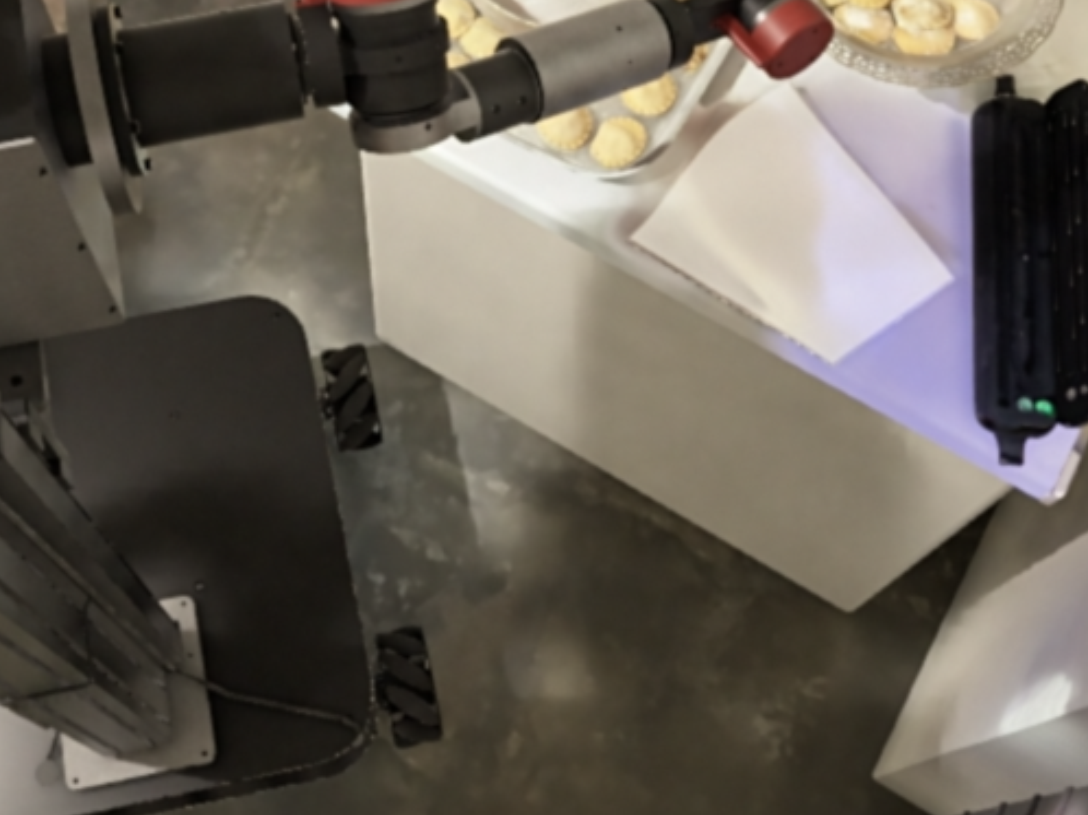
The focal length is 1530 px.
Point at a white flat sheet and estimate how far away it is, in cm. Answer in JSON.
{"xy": [722, 219], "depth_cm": 149.0}
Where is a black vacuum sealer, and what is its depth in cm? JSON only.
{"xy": [1014, 195], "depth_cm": 146.6}
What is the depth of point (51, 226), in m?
1.01
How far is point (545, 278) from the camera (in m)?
1.72
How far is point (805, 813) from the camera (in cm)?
200.6
